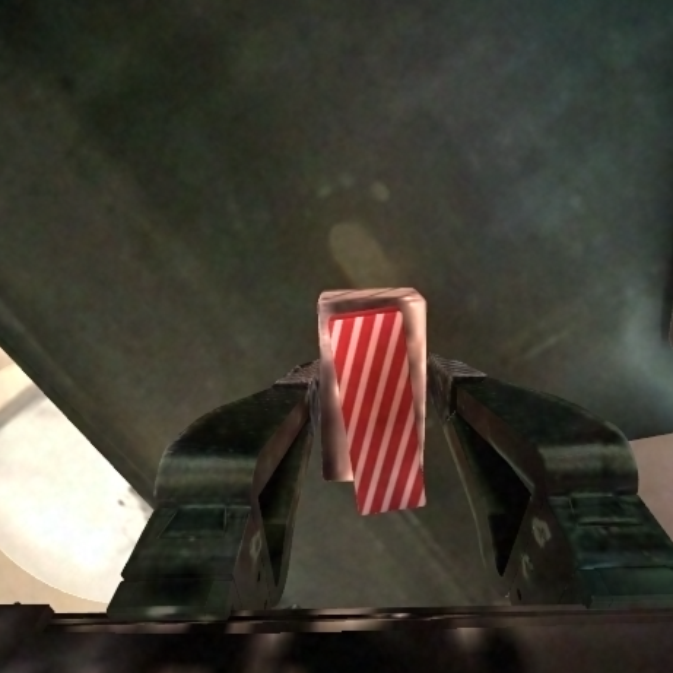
the striped block span	8 cm
the striped block span across	4 cm
depth at the striped block	12 cm
